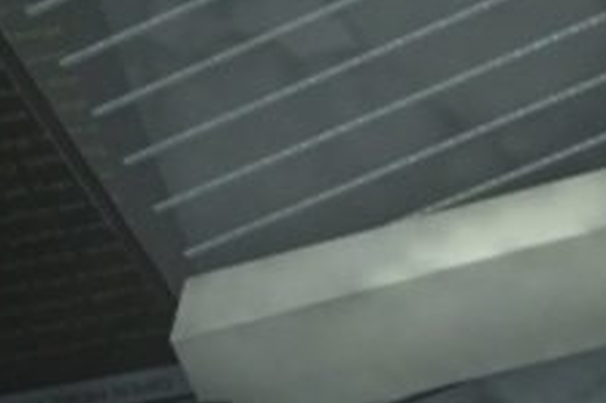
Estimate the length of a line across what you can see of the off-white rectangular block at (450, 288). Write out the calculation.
True span ≈ 2.9 cm
Edges: (431, 214), (474, 378)
Span in the image = √((474 - 431)² + (378 - 214)²) = 170 px
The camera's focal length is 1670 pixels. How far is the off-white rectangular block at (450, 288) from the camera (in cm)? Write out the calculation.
Distance from the camera = focal length · true span / span in the image = 1670 · 2.9 / 170 = 28.5 cm
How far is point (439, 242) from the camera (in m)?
0.282
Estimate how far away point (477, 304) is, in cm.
27.8
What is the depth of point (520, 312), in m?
0.279
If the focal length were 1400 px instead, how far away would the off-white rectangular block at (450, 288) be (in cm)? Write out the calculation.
Distance from the camera = focal length · true span / span in the image = 1400 · 2.9 / 170 = 23.9 cm
